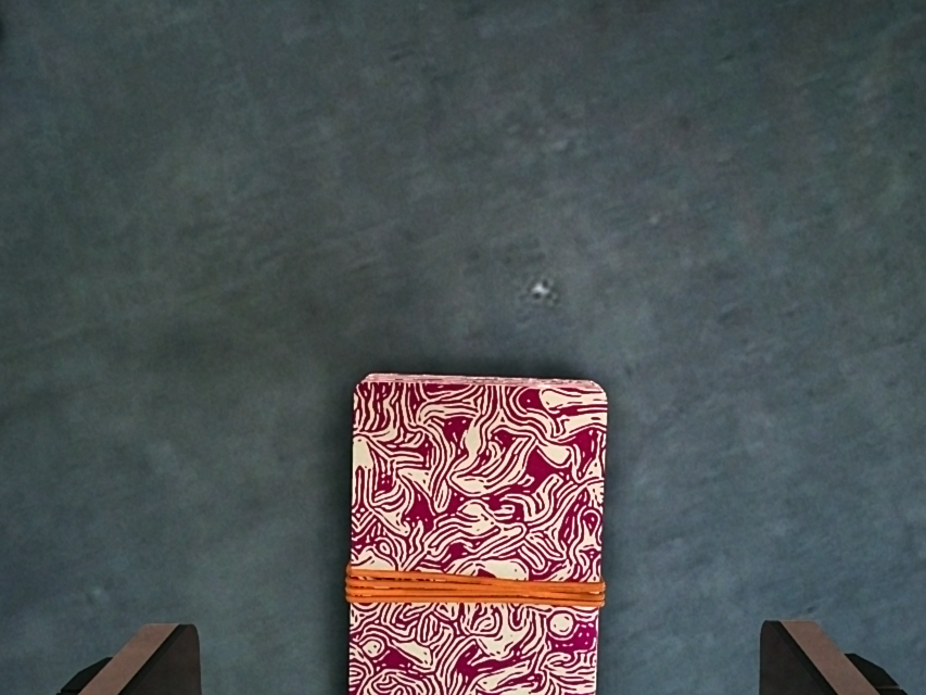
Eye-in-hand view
**Tell me how to nudge the arm so it's aiming right at the point at (63, 61).**
Left: 0.101 m / up: 0.112 m.

**How do I get my jaws over to the point at (732, 135)? Need all three directions.**
Right: 0.059 m / up: 0.094 m / forward: 0.085 m.

**How much more must the gripper move forward for its fingers to be level with the point at (866, 432)?**
Around 0.085 m.

**On which side, left or right, of the fingers is the point at (866, 432)?**
Right.

**Does the TCP fall short of the point at (63, 61) after 0.034 m along its heading?**
Yes.

